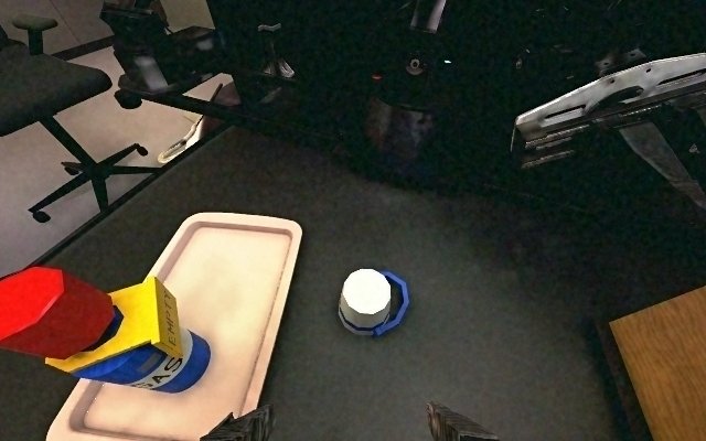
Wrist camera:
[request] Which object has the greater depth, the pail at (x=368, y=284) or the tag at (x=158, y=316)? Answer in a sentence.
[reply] Looking at the pail at (x=368, y=284) and the tag at (x=158, y=316), the one further back is the pail.
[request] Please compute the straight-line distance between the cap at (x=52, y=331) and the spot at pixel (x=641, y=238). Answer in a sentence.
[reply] A string stretched from the cap at (x=52, y=331) to the spot at pixel (x=641, y=238) would measure 21.5in.
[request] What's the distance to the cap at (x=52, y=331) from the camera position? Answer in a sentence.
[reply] The cap at (x=52, y=331) sits 4.3in from the camera.
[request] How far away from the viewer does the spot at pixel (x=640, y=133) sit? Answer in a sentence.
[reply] From where the picture was taken, the spot at pixel (x=640, y=133) is about 6.6in away.
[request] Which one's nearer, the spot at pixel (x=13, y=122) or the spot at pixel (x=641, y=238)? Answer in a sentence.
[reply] Between the spot at pixel (x=13, y=122) and the spot at pixel (x=641, y=238), the one more in the foreground is the spot at pixel (x=641, y=238).
